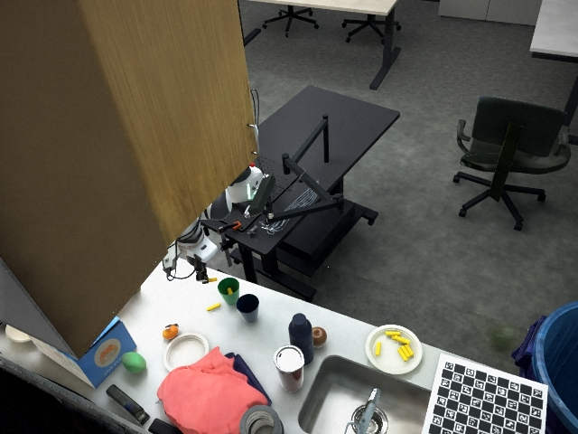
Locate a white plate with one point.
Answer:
(389, 353)

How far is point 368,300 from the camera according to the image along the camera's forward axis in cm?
275.6

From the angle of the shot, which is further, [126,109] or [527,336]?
[527,336]

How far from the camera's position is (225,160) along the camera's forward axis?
54.34 inches

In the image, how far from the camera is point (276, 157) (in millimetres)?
2409

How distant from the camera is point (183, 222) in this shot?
1305 millimetres

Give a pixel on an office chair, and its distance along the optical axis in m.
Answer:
[524,142], 2.585 m

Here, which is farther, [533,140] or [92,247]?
[533,140]

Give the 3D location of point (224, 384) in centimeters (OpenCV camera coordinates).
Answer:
(-19.8, 51.3, 146.9)

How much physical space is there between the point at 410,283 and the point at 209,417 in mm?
1720

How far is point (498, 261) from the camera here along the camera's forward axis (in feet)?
9.458

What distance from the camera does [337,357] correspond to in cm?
158.7

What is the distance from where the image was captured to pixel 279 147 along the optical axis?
2.465m

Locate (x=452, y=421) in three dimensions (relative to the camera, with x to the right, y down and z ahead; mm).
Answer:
(471, 591, 1387)

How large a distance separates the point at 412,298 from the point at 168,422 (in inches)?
66.19

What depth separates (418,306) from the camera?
2706mm

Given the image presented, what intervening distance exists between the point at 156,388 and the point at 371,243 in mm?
1833

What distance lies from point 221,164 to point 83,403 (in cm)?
81.6

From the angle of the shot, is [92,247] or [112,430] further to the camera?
[112,430]
